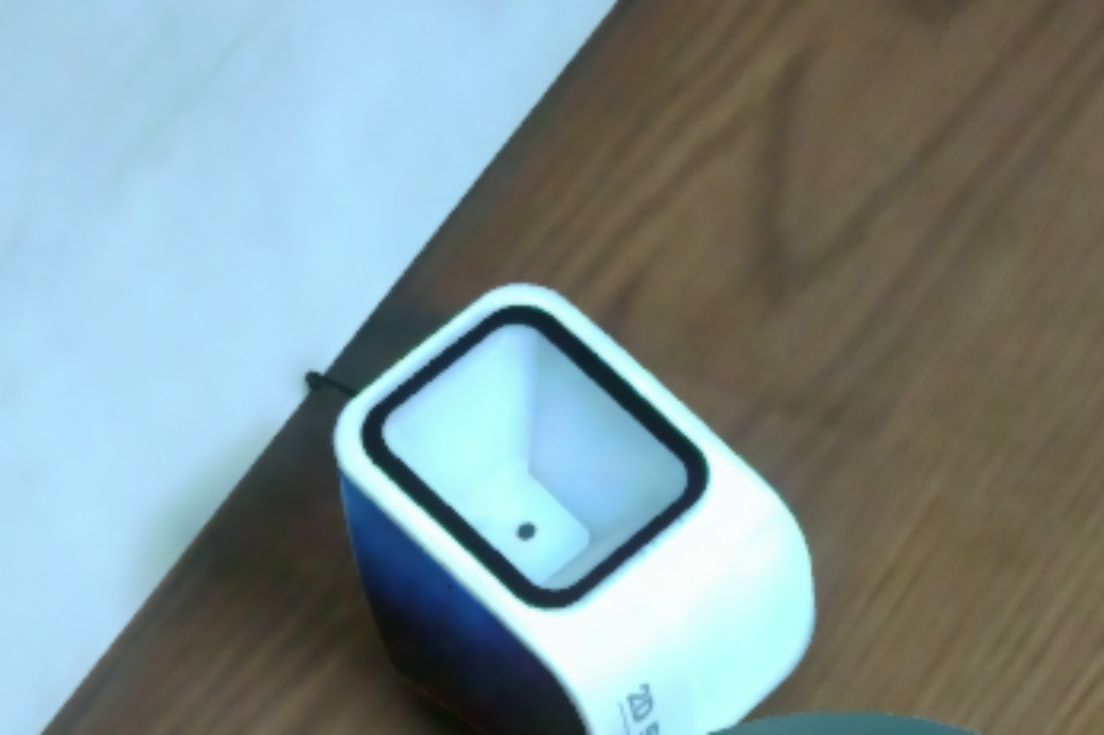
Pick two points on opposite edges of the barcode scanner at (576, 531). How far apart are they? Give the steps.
True size: about 11.0 cm
Endpoints: (418, 690), (693, 415)
Size in the image = sqrt((693 - 418)^2 + (690 - 415)^2) = 389 px
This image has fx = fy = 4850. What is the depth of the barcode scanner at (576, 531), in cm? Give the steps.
Depth = focal length * true size / size in the image = 4850 * 11.0 / 389 = 137.1 cm
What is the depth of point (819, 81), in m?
1.56
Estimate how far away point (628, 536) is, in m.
1.35
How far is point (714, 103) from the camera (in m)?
1.55
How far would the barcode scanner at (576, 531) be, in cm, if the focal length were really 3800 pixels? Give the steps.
Depth = focal length * true size / size in the image = 3800 * 11.0 / 389 = 107.5 cm
